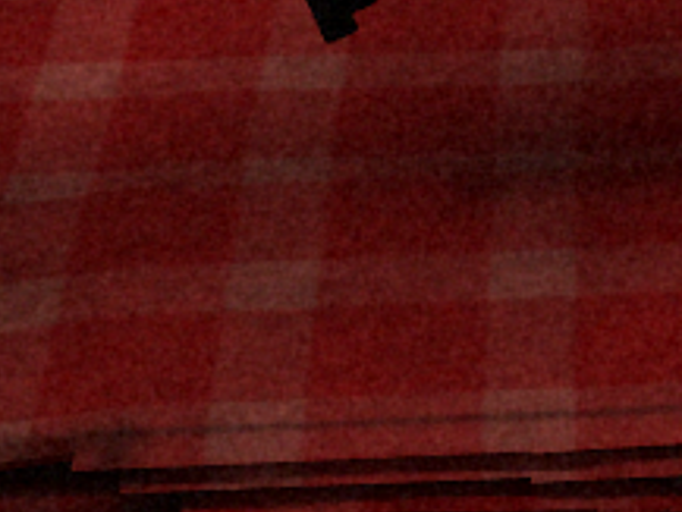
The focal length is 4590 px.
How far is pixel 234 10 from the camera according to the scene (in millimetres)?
797

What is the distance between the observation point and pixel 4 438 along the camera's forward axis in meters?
0.674

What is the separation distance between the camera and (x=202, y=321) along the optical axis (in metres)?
0.694

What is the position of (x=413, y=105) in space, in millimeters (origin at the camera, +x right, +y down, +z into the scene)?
(12, -25, 759)

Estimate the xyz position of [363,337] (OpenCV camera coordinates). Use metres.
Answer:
(0.003, 0.012, 0.686)

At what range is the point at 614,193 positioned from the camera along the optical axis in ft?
2.353

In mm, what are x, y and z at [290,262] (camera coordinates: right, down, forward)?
(-8, 1, 707)

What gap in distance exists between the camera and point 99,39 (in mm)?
791

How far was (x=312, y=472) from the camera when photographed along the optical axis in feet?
2.181

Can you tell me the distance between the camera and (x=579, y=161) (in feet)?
2.386

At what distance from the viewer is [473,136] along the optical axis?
74.7 centimetres

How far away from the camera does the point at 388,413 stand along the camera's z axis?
26.24 inches
